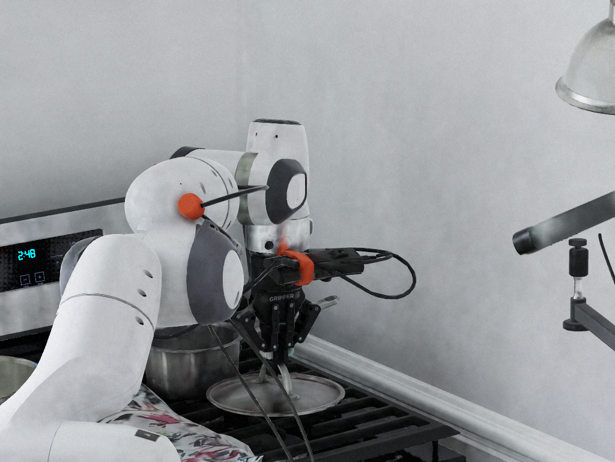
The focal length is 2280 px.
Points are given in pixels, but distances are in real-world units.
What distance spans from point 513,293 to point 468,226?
5.09 inches

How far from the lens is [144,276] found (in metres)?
2.53

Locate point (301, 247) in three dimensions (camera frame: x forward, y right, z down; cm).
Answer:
(310.1, -0.9, 2.2)

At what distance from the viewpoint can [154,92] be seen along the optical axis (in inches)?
141.74

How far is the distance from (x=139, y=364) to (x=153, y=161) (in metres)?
1.17

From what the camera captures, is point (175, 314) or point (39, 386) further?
point (175, 314)

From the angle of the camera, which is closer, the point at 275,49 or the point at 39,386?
the point at 39,386

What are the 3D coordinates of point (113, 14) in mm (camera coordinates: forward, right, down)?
(3532, -300, -334)

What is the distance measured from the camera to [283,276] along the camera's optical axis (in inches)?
119.04

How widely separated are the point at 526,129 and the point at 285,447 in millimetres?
593

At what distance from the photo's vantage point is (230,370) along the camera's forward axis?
330.7 cm

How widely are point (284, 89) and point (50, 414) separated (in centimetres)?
127.0

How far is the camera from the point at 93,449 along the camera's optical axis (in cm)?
236.7

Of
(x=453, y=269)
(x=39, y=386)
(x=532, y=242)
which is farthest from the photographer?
(x=453, y=269)

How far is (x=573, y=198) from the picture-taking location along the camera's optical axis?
3006 mm

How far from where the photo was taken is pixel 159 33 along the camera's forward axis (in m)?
3.58

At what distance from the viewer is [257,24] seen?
3.64 meters
